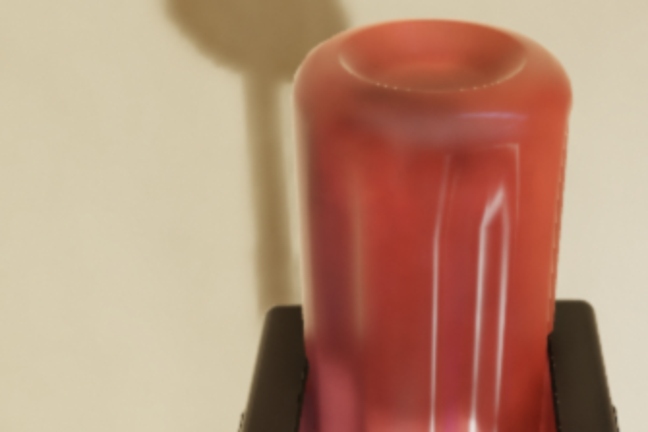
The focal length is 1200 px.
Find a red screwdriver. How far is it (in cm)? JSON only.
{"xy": [416, 231], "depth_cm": 12.2}
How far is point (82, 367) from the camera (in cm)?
24.6
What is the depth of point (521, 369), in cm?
13.5
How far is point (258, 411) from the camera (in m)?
0.134
